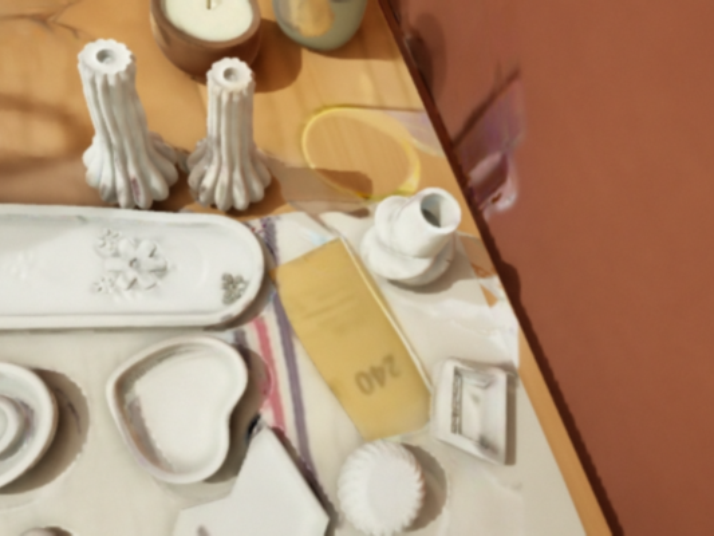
* **the small square dish at 478,422 distance from lens:** 12.1 inches
* **camera range to the white ribbed holder at 213,174:** 11.5 inches
* **the white heart dish at 181,433 distance from viewpoint:** 10.3 inches
* **estimated depth of the spot at 299,491:** 10.4 inches
* **the long white oval tray at 149,288 distance from lens:** 11.1 inches
